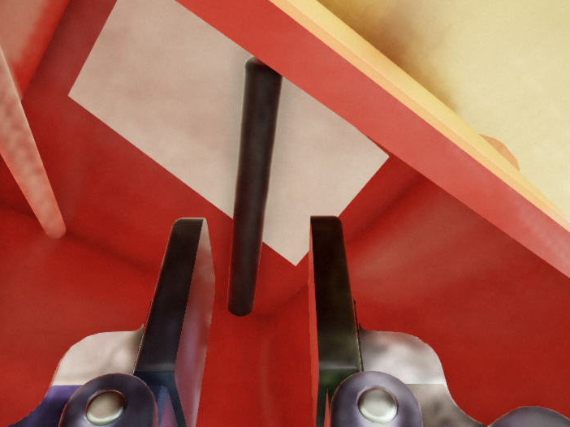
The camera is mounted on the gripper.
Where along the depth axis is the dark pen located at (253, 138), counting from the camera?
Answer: 0.135 m
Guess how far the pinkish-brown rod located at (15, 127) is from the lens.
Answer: 0.078 m
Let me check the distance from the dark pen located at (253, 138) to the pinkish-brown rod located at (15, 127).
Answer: 0.067 m
